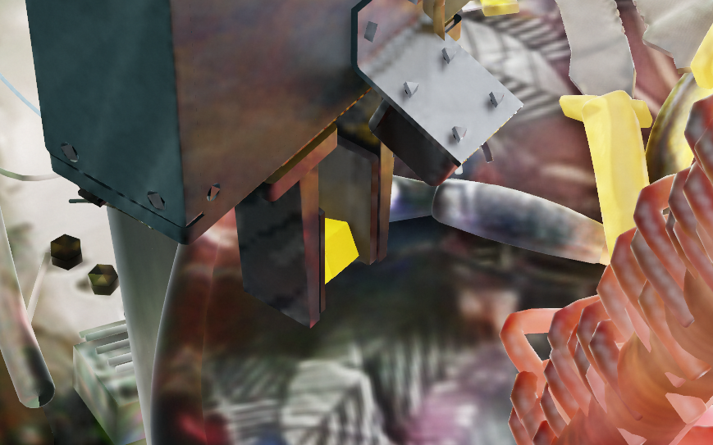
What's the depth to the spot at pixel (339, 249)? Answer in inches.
22.5 inches

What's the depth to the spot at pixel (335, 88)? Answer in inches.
19.3 inches

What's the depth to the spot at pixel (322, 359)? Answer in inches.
24.1 inches

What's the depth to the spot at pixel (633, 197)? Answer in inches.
24.0 inches

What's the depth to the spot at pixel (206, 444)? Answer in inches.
23.1 inches

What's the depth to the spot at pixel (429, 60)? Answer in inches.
19.7 inches

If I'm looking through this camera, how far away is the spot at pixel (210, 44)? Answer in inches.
17.1 inches

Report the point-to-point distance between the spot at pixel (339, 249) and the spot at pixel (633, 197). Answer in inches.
3.8 inches

